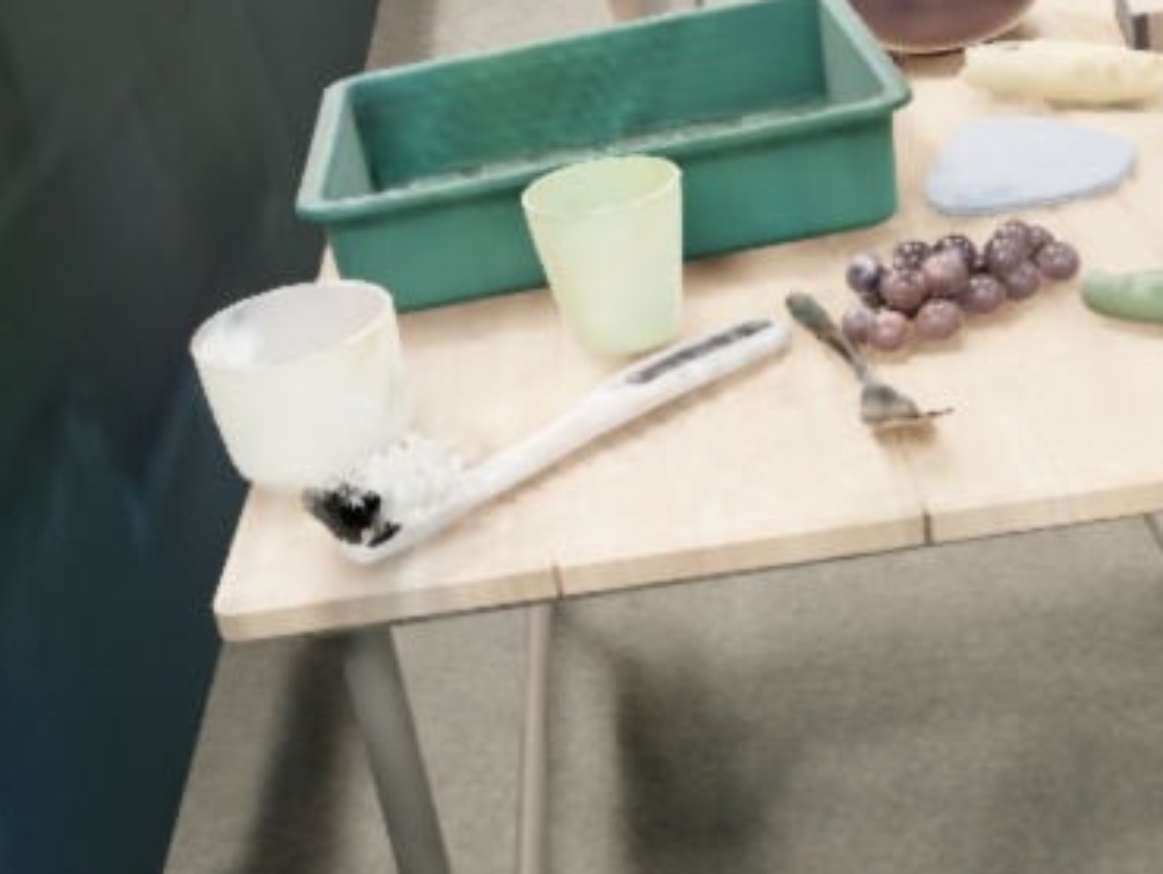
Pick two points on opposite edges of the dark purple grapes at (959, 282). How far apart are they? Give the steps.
True size ≈ 11.7 cm
Opposite edges: (849, 309), (1077, 255)
Apparent size = √((1077 - 849)² + (309 - 255)²) = 234 px
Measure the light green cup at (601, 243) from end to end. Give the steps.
True size ≈ 10.3 cm
Opposite edges: (601, 161), (601, 355)
Apparent size = 355 - 161 = 194 px
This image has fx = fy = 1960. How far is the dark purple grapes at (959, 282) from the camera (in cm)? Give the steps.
Distance from the camera = focal length · true size / apparent size = 1960 · 11.7 / 234 = 98.0 cm
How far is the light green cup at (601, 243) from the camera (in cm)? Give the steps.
Distance from the camera = focal length · true size / apparent size = 1960 · 10.3 / 194 = 104.1 cm
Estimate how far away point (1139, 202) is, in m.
1.027
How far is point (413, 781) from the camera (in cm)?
90.7
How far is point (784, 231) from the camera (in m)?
1.060
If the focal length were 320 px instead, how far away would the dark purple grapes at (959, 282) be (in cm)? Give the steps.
Distance from the camera = focal length · true size / apparent size = 320 · 11.7 / 234 = 16.0 cm
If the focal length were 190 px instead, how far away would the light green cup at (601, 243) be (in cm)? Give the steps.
Distance from the camera = focal length · true size / apparent size = 190 · 10.3 / 194 = 10.1 cm
